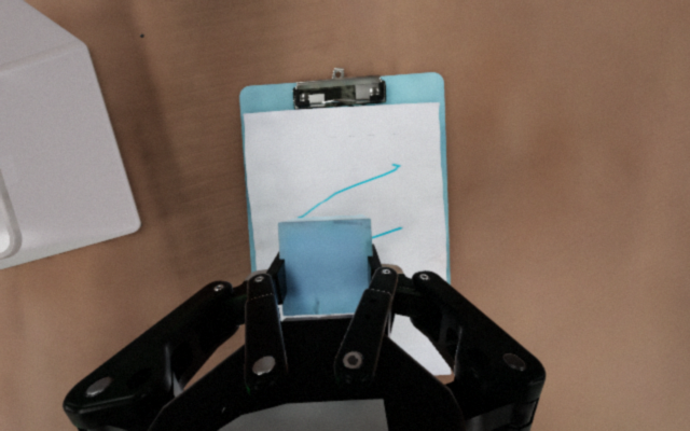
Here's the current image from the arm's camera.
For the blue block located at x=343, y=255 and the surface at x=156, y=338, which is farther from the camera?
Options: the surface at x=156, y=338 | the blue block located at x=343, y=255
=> the blue block located at x=343, y=255
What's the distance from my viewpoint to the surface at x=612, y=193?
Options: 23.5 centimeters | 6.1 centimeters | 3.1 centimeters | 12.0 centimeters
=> 23.5 centimeters
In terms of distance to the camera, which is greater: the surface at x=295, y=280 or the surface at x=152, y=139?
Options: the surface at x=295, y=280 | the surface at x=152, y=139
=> the surface at x=152, y=139
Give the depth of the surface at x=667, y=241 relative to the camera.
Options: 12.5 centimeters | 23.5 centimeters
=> 23.5 centimeters
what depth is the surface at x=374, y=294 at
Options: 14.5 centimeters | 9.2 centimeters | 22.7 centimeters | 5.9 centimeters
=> 9.2 centimeters
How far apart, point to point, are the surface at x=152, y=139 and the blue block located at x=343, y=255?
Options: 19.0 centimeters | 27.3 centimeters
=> 27.3 centimeters
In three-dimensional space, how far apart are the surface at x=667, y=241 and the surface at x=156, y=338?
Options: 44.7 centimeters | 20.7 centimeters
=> 44.7 centimeters
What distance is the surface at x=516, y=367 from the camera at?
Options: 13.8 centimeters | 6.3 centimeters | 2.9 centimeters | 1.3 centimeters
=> 6.3 centimeters
